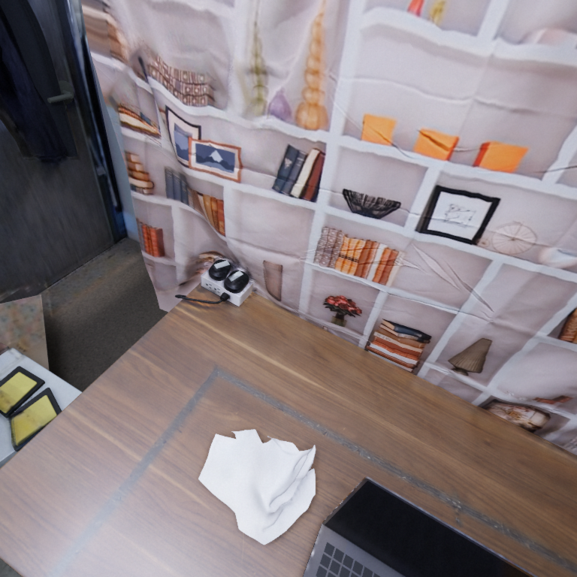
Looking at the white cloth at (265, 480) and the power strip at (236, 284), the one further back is the power strip.
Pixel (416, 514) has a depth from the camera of 0.487 m.
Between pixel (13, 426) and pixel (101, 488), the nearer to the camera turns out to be pixel (101, 488).
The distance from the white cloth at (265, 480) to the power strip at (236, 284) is 0.503 m.
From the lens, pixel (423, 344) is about 0.841 m away.
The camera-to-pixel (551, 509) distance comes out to 0.742 m.
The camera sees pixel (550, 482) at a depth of 0.783 m.
